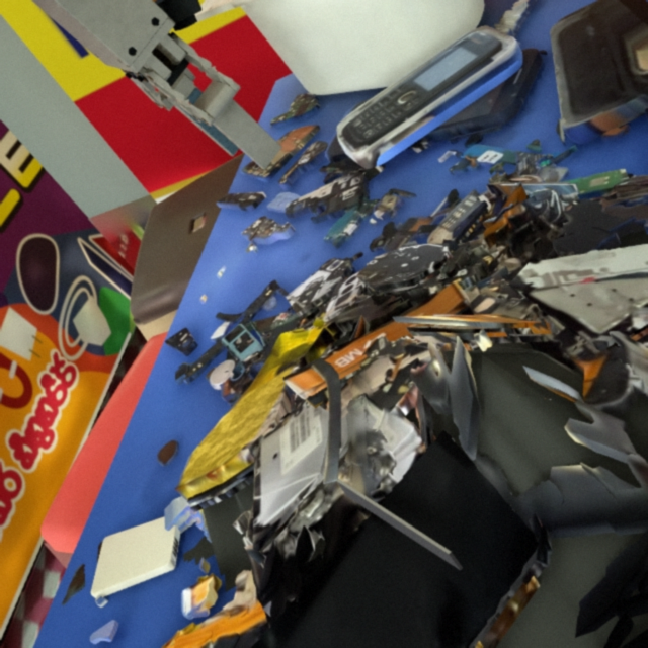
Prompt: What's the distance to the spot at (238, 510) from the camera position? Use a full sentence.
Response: The camera is separated from the spot at (238, 510) by 35.7 centimetres.

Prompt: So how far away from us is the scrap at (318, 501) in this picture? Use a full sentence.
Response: The distance between the lens and the scrap at (318, 501) is 28.1 centimetres.

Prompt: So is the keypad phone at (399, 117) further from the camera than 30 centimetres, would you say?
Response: Yes.

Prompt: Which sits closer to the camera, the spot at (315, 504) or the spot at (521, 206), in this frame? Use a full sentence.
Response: Between the spot at (315, 504) and the spot at (521, 206), the lens is nearest to the spot at (315, 504).

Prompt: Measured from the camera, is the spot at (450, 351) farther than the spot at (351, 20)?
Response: No.

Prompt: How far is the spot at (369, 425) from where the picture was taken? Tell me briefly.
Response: The spot at (369, 425) sits 28.8 centimetres from the camera.

